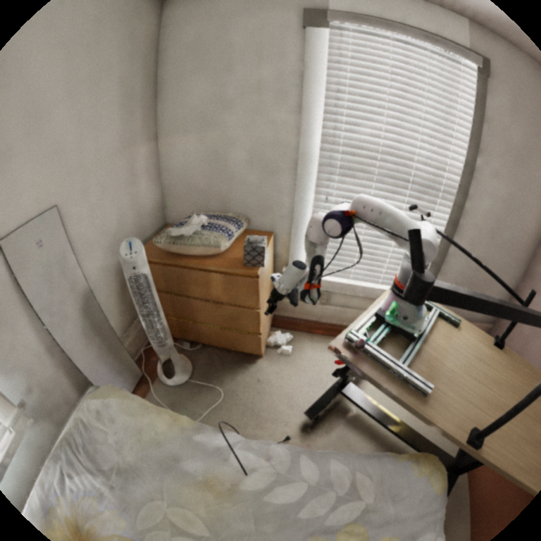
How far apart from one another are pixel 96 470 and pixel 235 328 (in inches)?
45.25

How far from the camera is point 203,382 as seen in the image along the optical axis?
144.8 centimetres

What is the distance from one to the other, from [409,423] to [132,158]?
2.45 metres

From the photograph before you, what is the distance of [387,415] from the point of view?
1.14m

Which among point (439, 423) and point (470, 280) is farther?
point (470, 280)

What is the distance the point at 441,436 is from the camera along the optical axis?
1.04m

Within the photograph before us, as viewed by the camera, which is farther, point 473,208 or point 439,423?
point 473,208

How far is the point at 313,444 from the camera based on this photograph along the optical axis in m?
1.12

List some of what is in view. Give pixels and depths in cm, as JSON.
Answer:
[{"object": "dresser drawer", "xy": [233, 289], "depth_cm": 130.9}, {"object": "white tower fan", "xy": [132, 256], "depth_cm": 93.8}, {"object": "leaning board", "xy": [28, 251], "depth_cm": 63.3}]

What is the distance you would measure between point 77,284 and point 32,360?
458 mm

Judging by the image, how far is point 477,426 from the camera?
477mm

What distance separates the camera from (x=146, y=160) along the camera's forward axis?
4.366 ft

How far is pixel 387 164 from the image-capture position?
1146 mm

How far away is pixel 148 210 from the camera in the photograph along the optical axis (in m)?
1.49

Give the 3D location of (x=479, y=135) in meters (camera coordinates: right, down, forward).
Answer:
(1.263, -0.815, 0.892)

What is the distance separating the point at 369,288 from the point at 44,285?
1.99 metres

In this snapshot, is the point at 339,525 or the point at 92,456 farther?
the point at 92,456

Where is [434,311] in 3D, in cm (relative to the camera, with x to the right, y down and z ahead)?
(77.0, 19.1, 93.7)
